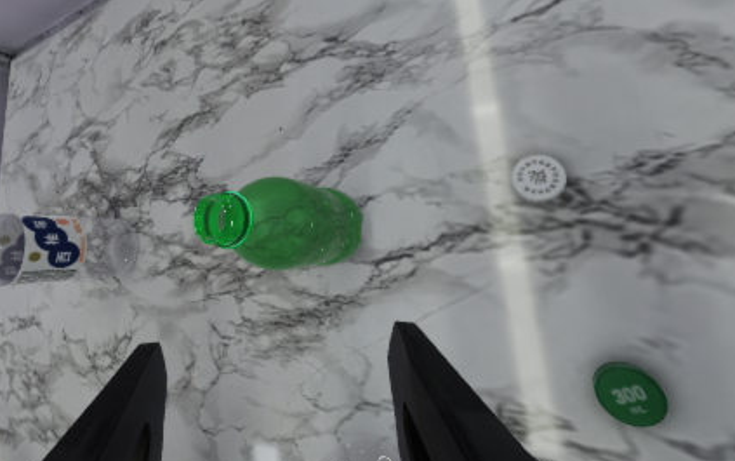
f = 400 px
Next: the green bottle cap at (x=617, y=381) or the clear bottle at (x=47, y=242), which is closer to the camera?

Between the green bottle cap at (x=617, y=381) and the clear bottle at (x=47, y=242), the one that comes first in depth is the green bottle cap.

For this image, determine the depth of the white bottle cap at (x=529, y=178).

The z-distance from the camera to the white bottle cap at (x=529, y=178) is 0.295 m.

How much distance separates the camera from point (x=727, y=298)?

The camera sees point (x=727, y=298) at a depth of 0.280 m.

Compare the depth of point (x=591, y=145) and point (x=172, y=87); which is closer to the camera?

Of point (x=172, y=87) and point (x=591, y=145), the one nearer the lens is point (x=591, y=145).

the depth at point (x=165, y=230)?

The camera is separated from point (x=165, y=230) by 0.421 m.

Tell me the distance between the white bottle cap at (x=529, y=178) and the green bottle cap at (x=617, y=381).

The estimated distance from the green bottle cap at (x=617, y=381) to the white bottle cap at (x=529, y=178) is 0.120 m.

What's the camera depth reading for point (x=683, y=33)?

From the lens, point (x=683, y=33) is about 0.280 m away.

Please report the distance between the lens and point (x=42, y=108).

From the lens, point (x=42, y=108) is about 0.527 m away.

